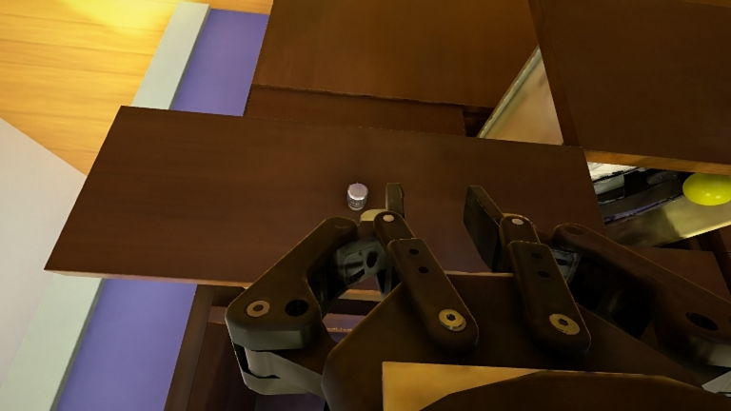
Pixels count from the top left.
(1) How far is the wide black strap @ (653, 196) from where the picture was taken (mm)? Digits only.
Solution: 405
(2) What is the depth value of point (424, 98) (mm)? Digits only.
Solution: 525
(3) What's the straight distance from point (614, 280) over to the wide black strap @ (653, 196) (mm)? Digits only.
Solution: 422
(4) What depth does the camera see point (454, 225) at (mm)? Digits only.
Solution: 208
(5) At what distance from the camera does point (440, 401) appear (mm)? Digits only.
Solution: 42
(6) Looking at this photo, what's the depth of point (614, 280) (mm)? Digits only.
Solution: 102
